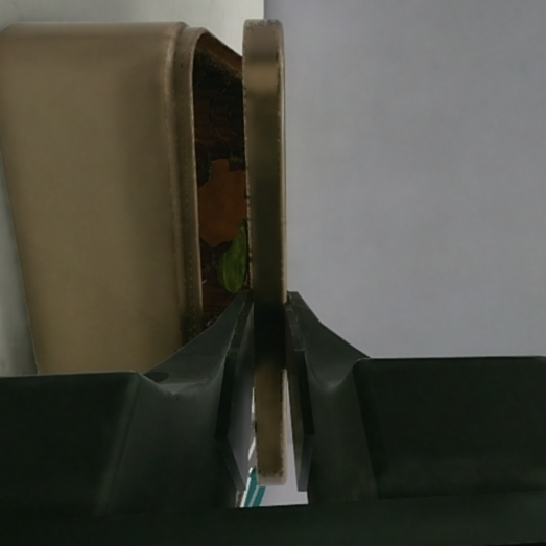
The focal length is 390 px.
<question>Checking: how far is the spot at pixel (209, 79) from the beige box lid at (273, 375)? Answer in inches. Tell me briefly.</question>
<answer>About 6 inches apart.</answer>
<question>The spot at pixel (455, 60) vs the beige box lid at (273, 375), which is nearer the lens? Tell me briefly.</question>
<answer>Should be the beige box lid at (273, 375).</answer>
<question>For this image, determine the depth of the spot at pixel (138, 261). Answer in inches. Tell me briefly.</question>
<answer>Estimated at 5 inches.</answer>
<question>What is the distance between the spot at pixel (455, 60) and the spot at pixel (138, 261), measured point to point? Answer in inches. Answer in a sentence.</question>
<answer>It's about 28 inches.</answer>
